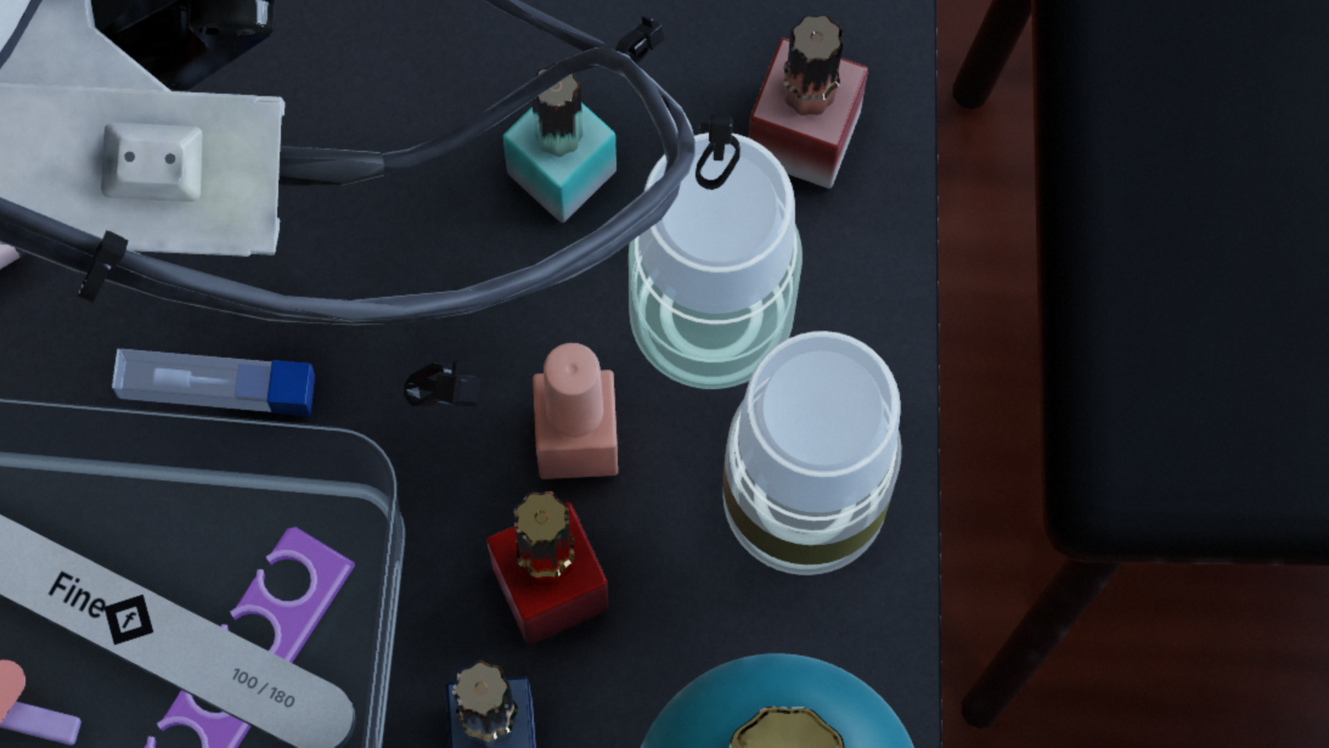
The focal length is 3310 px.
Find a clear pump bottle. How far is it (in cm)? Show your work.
Location: (825, 495)
Opposite edges: (729, 428), (897, 476)
Apparent size = sqrt((897 - 729)^2 + (476 - 428)^2) = 175 px
Actual size: about 5.3 cm
Depth = focal length * actual size / apparent size = 3310 * 5.3 / 175 = 100.2 cm
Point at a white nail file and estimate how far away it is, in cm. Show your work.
Location: (120, 628)
Opposite edges: (96, 645), (130, 581)
Apparent size = sqrt((130 - 96)^2 + (645 - 581)^2) = 72 px
Actual size: about 2.3 cm
Depth = focal length * actual size / apparent size = 3310 * 2.3 / 72 = 105.7 cm
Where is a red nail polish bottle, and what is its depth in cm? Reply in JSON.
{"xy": [558, 608], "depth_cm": 102.4}
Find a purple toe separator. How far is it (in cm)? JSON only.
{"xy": [287, 616], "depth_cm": 105.3}
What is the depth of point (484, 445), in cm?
107.8
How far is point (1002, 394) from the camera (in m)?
1.843
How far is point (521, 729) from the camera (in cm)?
101.2
